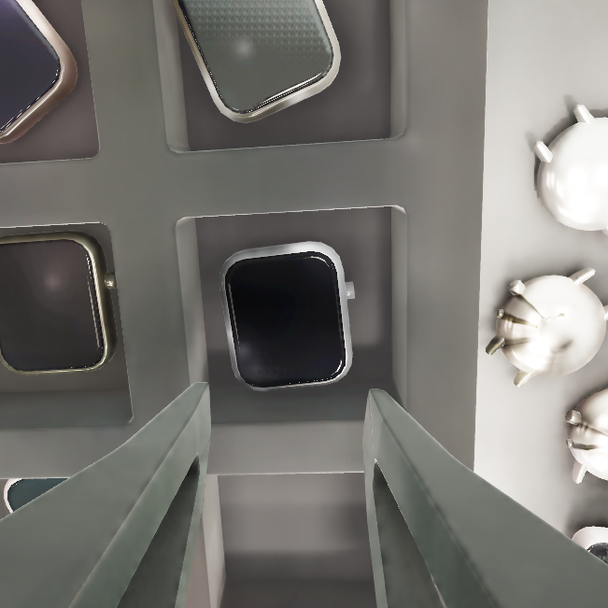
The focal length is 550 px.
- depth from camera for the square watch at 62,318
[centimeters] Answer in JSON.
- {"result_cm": 16.4}
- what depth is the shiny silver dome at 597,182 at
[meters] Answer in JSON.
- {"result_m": 0.199}
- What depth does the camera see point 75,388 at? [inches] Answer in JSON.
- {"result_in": 7.2}
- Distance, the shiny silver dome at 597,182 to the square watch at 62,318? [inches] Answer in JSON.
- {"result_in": 7.3}
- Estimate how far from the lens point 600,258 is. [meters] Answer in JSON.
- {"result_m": 0.218}
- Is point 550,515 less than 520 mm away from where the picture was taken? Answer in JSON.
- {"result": true}
